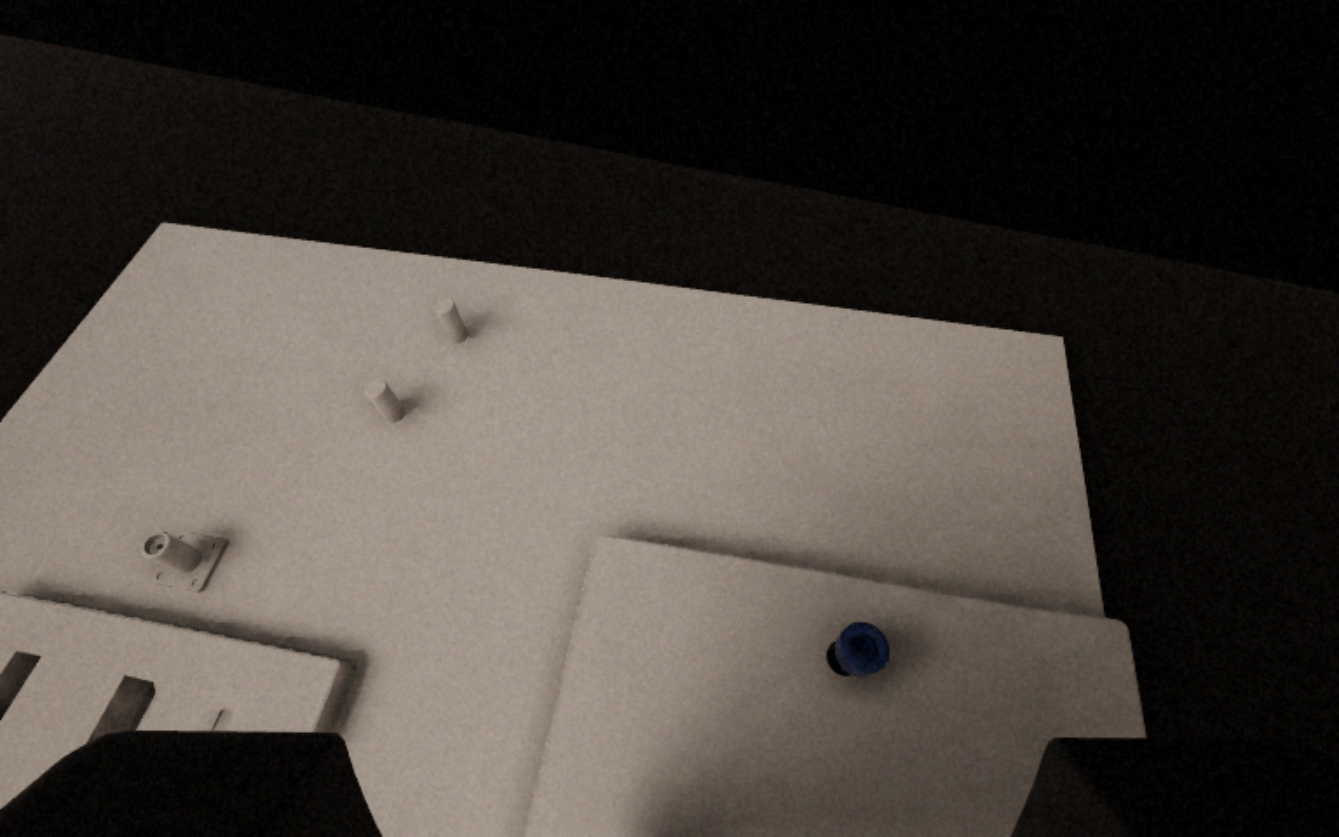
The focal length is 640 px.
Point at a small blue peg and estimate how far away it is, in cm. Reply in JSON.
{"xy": [865, 654], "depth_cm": 16.5}
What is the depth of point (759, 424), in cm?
22.7
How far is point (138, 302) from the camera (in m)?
0.26
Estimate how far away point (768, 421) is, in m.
0.23
